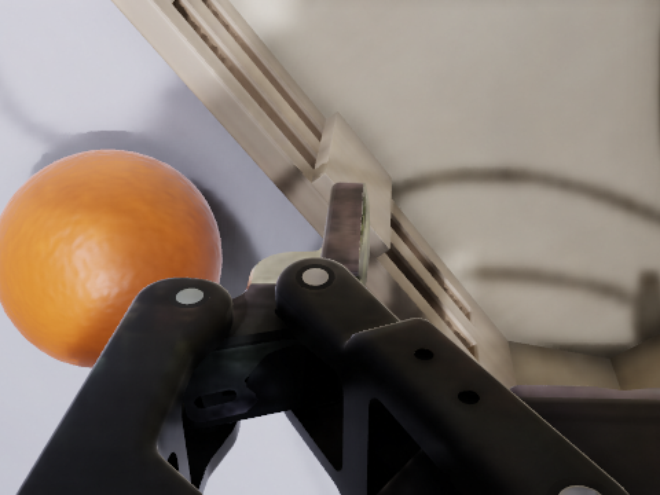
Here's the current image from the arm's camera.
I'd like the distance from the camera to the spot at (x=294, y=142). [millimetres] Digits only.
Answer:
232
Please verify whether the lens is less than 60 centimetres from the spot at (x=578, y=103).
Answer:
Yes.
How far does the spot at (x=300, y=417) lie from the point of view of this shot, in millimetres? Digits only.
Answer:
125
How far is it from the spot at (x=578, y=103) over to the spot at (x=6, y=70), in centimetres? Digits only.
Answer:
19.0
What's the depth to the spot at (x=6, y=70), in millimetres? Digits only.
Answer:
264
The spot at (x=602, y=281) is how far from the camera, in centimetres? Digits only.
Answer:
28.3
